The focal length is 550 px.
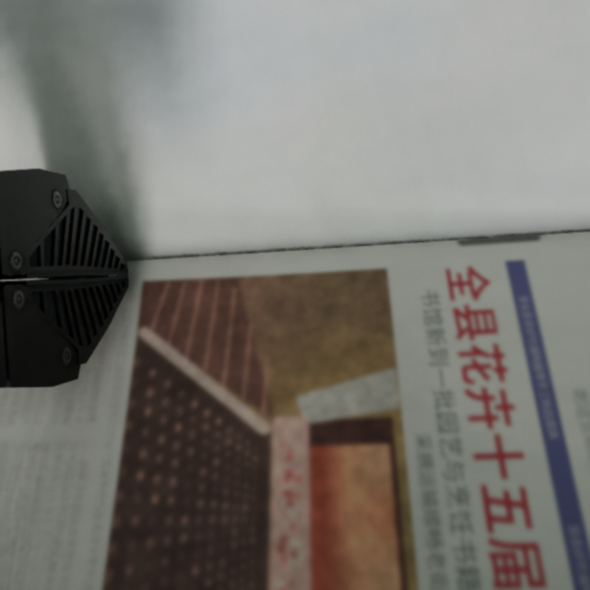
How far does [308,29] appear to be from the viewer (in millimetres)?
169

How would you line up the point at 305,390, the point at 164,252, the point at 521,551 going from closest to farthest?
the point at 521,551
the point at 305,390
the point at 164,252

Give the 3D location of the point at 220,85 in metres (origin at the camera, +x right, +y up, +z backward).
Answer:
(-0.024, 0.068, -0.177)

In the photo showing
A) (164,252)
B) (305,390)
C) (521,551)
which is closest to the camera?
(521,551)

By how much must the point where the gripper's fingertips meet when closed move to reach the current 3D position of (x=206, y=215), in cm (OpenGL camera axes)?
(4.3, 2.2, 0.2)

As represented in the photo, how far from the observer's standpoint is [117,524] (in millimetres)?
166

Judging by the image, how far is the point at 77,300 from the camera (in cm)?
16.5

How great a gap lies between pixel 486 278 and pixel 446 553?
0.294 ft

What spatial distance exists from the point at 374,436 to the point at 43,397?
111 millimetres

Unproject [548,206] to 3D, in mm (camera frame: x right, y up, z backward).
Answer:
(90, 31, -194)

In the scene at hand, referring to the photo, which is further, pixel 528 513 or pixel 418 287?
pixel 418 287

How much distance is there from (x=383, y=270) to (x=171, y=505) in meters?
0.104

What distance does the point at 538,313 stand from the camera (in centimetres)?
18.4

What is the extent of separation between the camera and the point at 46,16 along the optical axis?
169 mm

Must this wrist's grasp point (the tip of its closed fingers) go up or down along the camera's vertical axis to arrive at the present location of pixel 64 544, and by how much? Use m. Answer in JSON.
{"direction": "down", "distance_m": 0.082}

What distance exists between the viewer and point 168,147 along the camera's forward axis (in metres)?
0.188

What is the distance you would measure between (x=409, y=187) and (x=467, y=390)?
0.235 feet

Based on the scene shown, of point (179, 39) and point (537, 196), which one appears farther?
point (537, 196)

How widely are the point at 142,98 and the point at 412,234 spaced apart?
104 mm

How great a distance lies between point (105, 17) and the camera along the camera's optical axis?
0.169 m

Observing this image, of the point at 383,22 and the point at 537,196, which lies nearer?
the point at 383,22

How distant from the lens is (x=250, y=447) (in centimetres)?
17.3

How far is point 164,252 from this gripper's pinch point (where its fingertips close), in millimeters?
28

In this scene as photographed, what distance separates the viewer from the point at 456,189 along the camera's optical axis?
7.56 inches

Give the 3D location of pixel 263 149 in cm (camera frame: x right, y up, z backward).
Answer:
(-1.1, 4.9, -18.7)

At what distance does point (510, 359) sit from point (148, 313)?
0.407 ft
